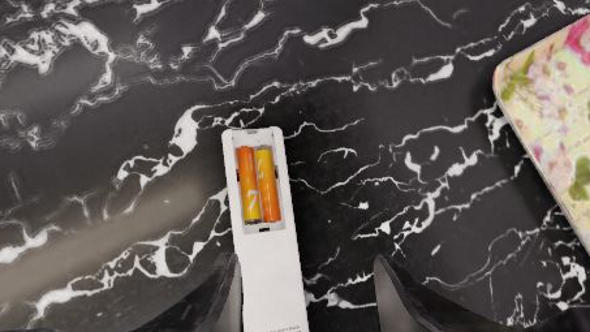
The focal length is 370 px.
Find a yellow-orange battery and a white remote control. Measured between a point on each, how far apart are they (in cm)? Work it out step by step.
Yellow-orange battery: at (267, 198), depth ~ 21.4 cm
White remote control: at (272, 294), depth ~ 20.5 cm
Gap across the image ~ 5.4 cm
Depth gap = 21.4 - 20.5 = 0.9 cm
Straight-line distance = sqrt(gap across the image**2 + depth gap**2) = sqrt(5.4**2 + 0.9**2) = 5.5 cm
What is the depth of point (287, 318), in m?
0.204
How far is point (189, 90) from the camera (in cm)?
23.3
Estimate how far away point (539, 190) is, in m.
0.282
